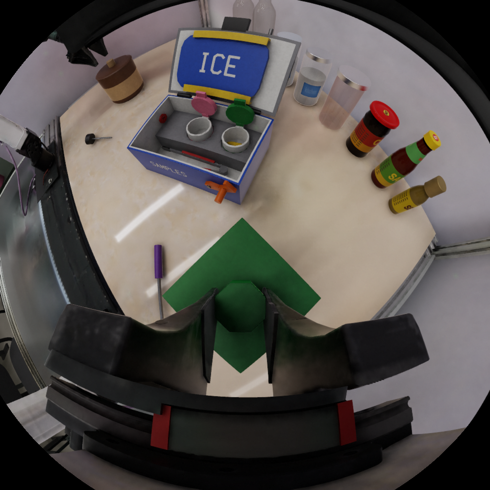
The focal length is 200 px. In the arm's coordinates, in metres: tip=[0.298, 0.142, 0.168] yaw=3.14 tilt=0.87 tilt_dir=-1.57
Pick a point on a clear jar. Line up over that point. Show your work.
Clear jar: pixel (306, 81)
Where the gripper would land: (242, 276)
Error right in the picture ≈ 0.132 m
Error up in the picture ≈ 0.403 m
Picture right, in the arm's axes = (cos(yaw), sin(yaw)) = (cos(3.14), sin(3.14)) = (-1.000, 0.002)
Picture up, in the arm's axes = (-sin(yaw), cos(yaw)) = (-0.002, -1.000)
Move = error right × picture right + error up × picture up = 0.132 × (-1.000, 0.002) + 0.403 × (-0.002, -1.000) = (-0.133, -0.403) m
Target = tip + move = (0.298, 0.142) + (-0.133, -0.403) = (0.165, -0.261) m
Length of the move = √((-0.133)² + (-0.403)²) = 0.424 m
Lined up before the move (within 0.02 m)? 0.424 ≥ 0.02, so no
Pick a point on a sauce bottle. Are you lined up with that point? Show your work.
Sauce bottle: pixel (380, 178)
Where the gripper would land: (242, 276)
Error right in the picture ≈ 0.286 m
Error up in the picture ≈ 0.193 m
Picture right, in the arm's axes = (cos(yaw), sin(yaw)) = (cos(3.14), sin(3.14)) = (-1.000, 0.002)
Picture up, in the arm's axes = (-sin(yaw), cos(yaw)) = (-0.002, -1.000)
Move = error right × picture right + error up × picture up = 0.286 × (-1.000, 0.002) + 0.193 × (-0.002, -1.000) = (-0.286, -0.192) m
Target = tip + move = (0.298, 0.142) + (-0.286, -0.192) = (0.012, -0.050) m
Length of the move = √((-0.286)² + (-0.192)²) = 0.344 m
Lined up (within 0.02 m)? 0.344 ≥ 0.02, so no
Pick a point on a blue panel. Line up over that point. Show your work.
Blue panel: pixel (209, 55)
Where the gripper would land: (242, 276)
Error right in the picture ≈ -0.059 m
Error up in the picture ≈ 0.350 m
Picture right, in the arm's axes = (cos(yaw), sin(yaw)) = (cos(3.14), sin(3.14)) = (-1.000, 0.002)
Picture up, in the arm's axes = (-sin(yaw), cos(yaw)) = (-0.002, -1.000)
Move = error right × picture right + error up × picture up = -0.059 × (-1.000, 0.002) + 0.350 × (-0.002, -1.000) = (0.058, -0.350) m
Target = tip + move = (0.298, 0.142) + (0.058, -0.350) = (0.356, -0.208) m
Length of the move = √(0.058² + (-0.350)²) = 0.355 m
Lined up before the move (within 0.02 m)? 0.355 ≥ 0.02, so no
